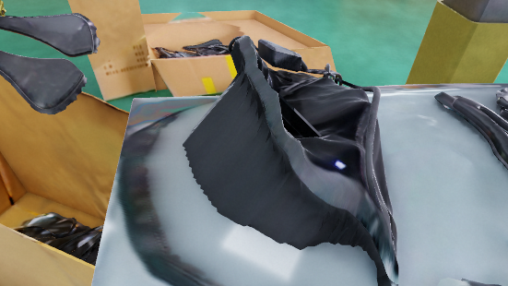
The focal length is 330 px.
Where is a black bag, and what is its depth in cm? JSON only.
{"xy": [253, 140], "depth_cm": 29.1}
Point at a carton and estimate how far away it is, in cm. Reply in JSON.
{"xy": [128, 66], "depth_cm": 162.4}
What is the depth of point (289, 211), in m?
0.271
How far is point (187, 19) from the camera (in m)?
2.216
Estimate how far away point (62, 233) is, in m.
1.050
